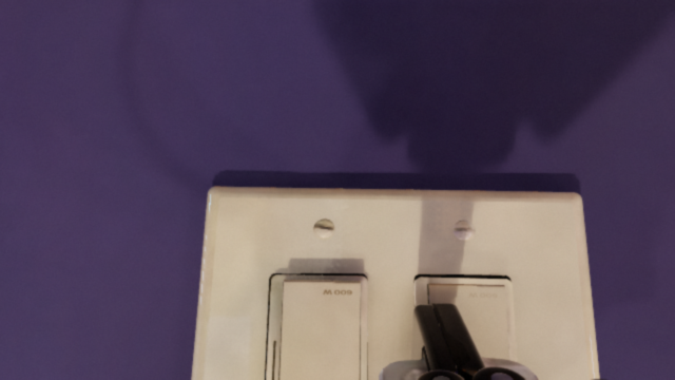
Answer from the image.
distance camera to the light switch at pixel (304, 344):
17.3cm
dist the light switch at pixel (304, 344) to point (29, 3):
16.4cm
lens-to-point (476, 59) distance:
21.1cm
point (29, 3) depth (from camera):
21.5cm
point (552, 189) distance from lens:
19.8cm
